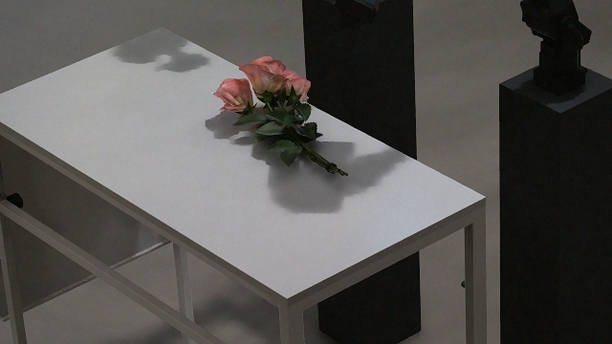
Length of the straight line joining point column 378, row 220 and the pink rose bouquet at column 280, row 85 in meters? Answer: 0.35 m
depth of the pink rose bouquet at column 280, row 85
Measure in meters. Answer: 3.76 m
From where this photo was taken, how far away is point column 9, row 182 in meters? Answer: 4.01 m
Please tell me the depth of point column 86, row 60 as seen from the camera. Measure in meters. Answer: 4.01 m
